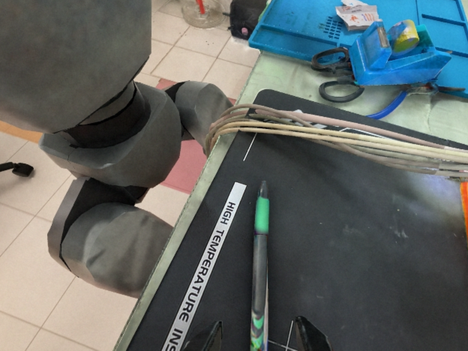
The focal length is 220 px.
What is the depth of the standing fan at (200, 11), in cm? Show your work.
Physical span ≈ 30.4 cm
Endpoints: (185, 3), (222, 23)
Span in the image = √((222 - 185)² + (23 - 3)²) = 42 px
Distance = focal length · physical span / span in the image = 220 · 30.4 / 42 = 159.2 cm
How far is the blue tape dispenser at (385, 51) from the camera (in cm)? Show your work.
Physical span ≈ 9.0 cm
Endpoints: (348, 53), (436, 49)
Span in the image = √((436 - 348)² + (53 - 49)²) = 88 px
Distance = focal length · physical span / span in the image = 220 · 9.0 / 88 = 22.5 cm
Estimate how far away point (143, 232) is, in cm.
26.7
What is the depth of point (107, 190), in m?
0.272
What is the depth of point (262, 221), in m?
0.145
